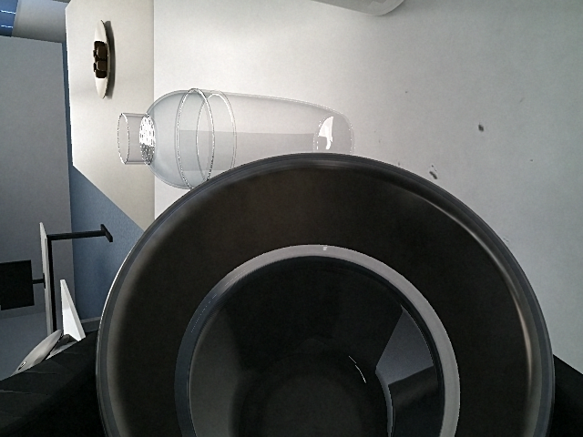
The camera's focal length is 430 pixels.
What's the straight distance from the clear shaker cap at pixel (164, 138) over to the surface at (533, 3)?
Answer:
27 cm
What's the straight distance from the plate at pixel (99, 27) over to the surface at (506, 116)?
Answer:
141 cm
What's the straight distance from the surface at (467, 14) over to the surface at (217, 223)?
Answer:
29 cm
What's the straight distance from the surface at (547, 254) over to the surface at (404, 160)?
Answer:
14 cm
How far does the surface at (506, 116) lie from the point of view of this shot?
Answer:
29 cm
